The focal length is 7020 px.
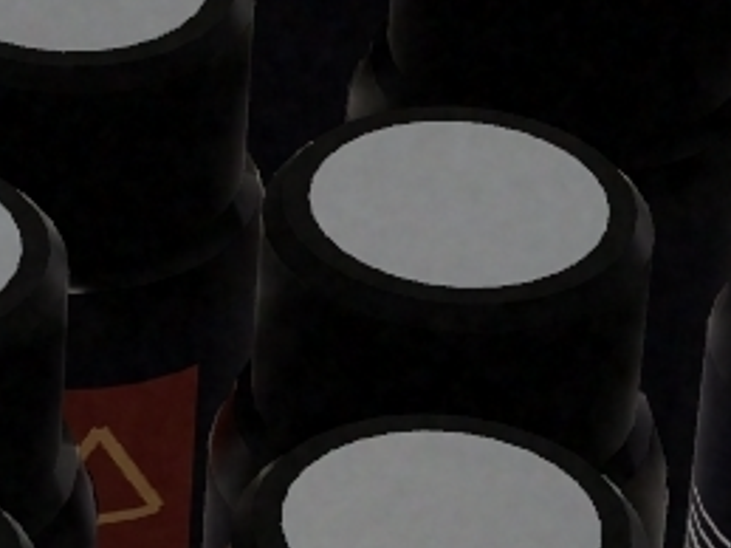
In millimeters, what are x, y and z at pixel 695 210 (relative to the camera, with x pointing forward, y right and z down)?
(532, 25, -5)

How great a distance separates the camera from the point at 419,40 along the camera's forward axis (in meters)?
0.530

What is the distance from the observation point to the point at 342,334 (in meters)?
0.484

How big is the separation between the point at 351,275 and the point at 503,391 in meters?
0.013

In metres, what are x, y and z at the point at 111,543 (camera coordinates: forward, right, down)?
(0.522, -0.019, 0.020)

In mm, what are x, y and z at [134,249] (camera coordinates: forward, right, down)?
(511, -17, -2)

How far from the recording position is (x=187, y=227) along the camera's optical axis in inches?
20.22

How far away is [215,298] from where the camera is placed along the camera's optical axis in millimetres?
516

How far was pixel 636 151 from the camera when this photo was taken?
52.9 centimetres

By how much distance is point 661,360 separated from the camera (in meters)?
0.538

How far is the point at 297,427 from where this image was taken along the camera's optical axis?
19.32 inches

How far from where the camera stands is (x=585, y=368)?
48.6cm

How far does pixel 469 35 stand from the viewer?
0.525 m
